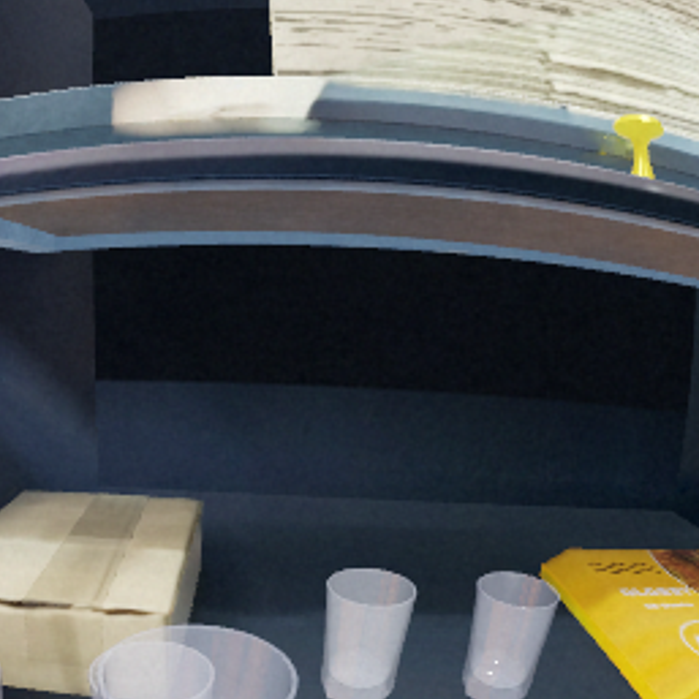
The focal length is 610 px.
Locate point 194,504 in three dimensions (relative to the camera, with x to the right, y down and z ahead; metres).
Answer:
(-0.123, 0.124, 0.469)

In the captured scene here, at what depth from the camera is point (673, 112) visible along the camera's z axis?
0.310 metres

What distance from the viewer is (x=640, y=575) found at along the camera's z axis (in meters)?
0.479

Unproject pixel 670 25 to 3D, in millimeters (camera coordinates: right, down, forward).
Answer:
(204, -194, 308)

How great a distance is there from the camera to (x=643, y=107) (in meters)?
0.307

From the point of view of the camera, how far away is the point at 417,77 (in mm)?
292

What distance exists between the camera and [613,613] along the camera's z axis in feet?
1.370

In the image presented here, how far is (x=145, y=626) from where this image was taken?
0.929 ft

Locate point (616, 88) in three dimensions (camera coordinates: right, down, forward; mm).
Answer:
(154, -145, 305)

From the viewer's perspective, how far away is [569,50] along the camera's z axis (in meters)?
0.301

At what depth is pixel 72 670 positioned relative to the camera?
278mm

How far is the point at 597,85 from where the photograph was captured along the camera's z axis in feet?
0.995
